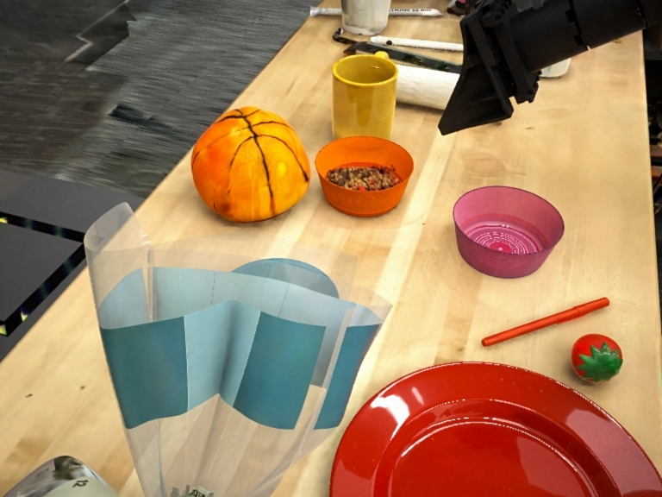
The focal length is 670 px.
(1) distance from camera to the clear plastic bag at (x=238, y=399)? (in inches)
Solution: 14.9
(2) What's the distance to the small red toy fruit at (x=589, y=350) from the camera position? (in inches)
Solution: 23.6
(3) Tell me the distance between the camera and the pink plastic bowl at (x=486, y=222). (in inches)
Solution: 31.2
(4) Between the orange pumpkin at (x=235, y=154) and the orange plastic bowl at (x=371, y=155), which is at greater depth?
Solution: orange plastic bowl
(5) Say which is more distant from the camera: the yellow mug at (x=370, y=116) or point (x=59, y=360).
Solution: yellow mug at (x=370, y=116)
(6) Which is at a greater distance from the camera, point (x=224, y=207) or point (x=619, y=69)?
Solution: point (x=619, y=69)
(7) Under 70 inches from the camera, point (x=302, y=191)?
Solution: yes
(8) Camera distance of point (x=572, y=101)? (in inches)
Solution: 40.4
